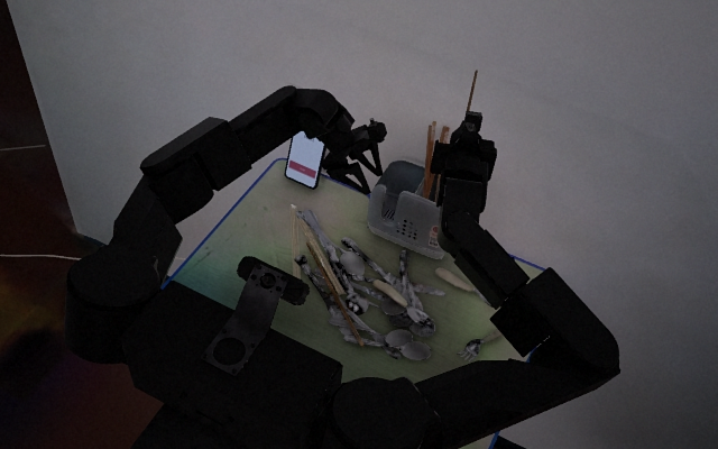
- Which of point (595, 321) and the fork seen at (412, 311) is the camera farther from? Reply in plain English.
- Of point (595, 321) and the fork seen at (412, 311), the camera is farther from the fork seen at (412, 311).
- Quick one: depth of point (242, 295)? Reply in plain English.
- The distance between the lens and point (242, 295) is 1.049 m.
- How far is point (410, 189) from where the picture was taken? Reply in plain English.
- The picture puts point (410, 189) at a depth of 1.637 m.
- Between the fork seen at (412, 311) and point (410, 189), how far is it? Reply in plain English.
- As the crow flies, point (410, 189) to the fork seen at (412, 311) is 0.257 m.
- How far away from the viewer does point (241, 372) sit? Reply in plain English.
- From where the picture was taken, point (241, 372) is about 1.006 m away.
